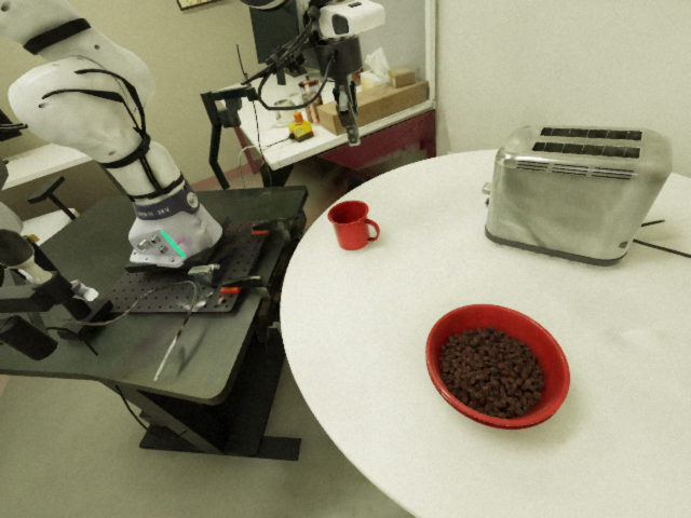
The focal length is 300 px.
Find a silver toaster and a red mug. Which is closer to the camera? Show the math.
Silver toaster: at (572, 181), depth ≈ 46.6 cm
Red mug: at (344, 229), depth ≈ 64.9 cm
Depths: 46.6 < 64.9
Closer: silver toaster
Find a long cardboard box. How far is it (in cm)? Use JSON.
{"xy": [391, 98], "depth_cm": 125.2}
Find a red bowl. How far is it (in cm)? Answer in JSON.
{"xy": [523, 325], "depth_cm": 42.1}
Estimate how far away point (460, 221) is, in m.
0.698
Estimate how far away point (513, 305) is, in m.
0.513
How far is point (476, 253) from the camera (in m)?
0.617
